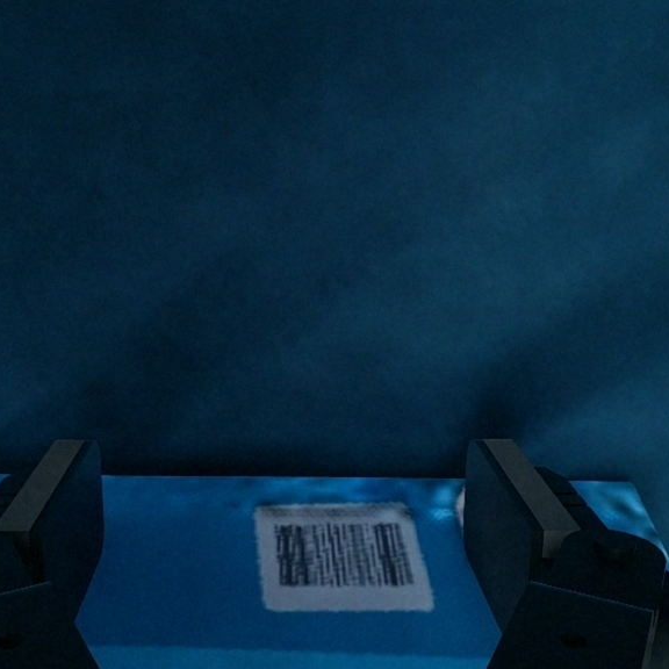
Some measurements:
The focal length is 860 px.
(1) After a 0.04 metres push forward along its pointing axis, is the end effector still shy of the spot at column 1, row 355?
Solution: Nope.
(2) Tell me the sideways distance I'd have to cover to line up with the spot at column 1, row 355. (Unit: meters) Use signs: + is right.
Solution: -0.053
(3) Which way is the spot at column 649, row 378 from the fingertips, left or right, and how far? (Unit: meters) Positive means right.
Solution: +0.069
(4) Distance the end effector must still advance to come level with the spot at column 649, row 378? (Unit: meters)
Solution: 0.015
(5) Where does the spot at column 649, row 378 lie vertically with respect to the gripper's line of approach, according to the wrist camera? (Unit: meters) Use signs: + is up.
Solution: +0.016
